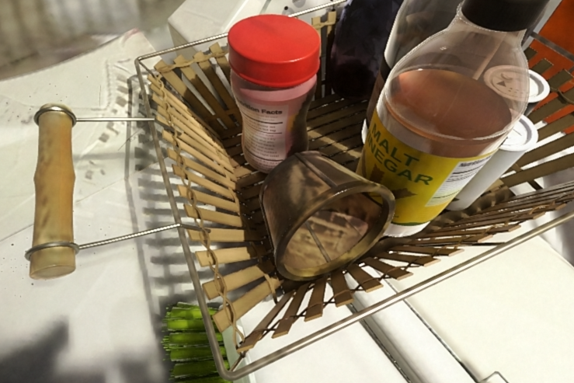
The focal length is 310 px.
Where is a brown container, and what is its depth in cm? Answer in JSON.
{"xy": [324, 201], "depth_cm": 18.3}
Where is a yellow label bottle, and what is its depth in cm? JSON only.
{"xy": [450, 139], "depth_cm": 15.7}
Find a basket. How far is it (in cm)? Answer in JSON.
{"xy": [60, 262], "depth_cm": 14.5}
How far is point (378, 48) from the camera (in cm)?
32.3
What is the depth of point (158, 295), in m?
0.266
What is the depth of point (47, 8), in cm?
49.6
